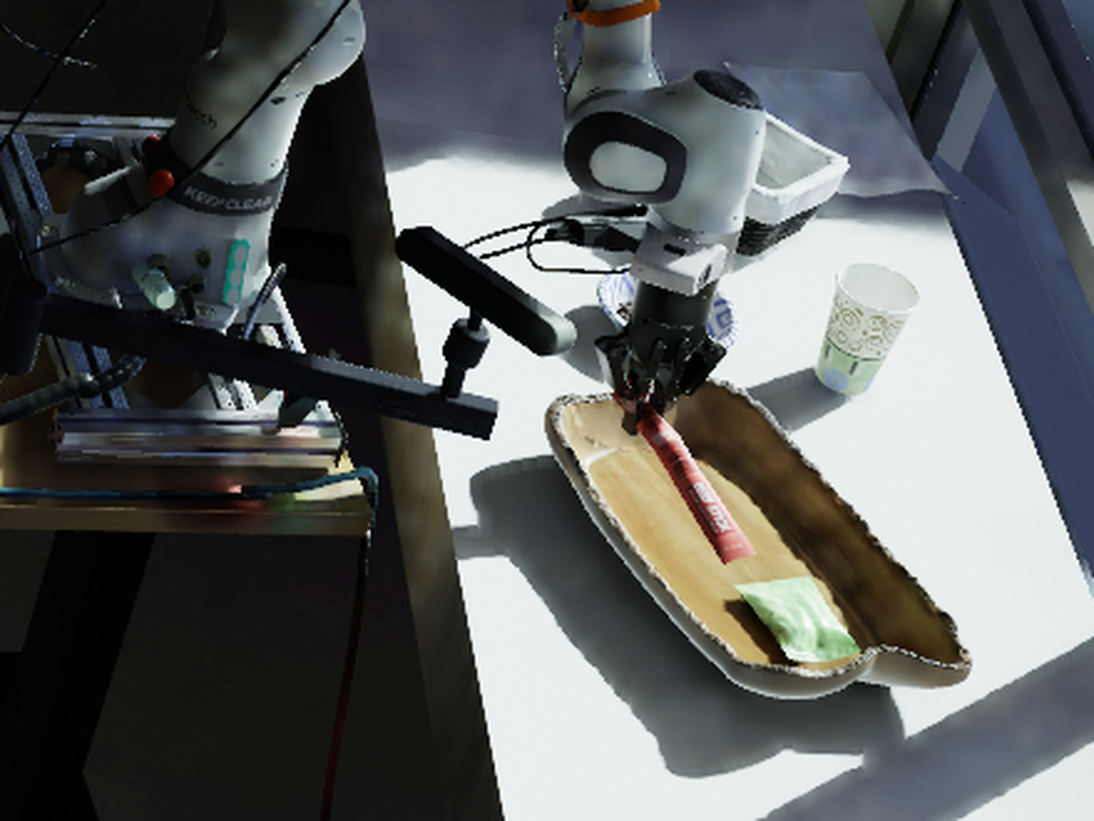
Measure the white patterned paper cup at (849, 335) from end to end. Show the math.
True size: about 13.3 cm
Opposite edges: (822, 382), (889, 268)
Apparent size = sqrt((889 - 822)^2 + (382 - 268)^2) = 132 px
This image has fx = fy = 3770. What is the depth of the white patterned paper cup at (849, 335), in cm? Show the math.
Depth = focal length * true size / apparent size = 3770 * 13.3 / 132 = 379.9 cm
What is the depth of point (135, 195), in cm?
356.2
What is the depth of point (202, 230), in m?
3.55
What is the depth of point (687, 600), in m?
3.47
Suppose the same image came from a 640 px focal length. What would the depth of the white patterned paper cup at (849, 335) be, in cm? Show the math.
Depth = focal length * true size / apparent size = 640 * 13.3 / 132 = 64.5 cm
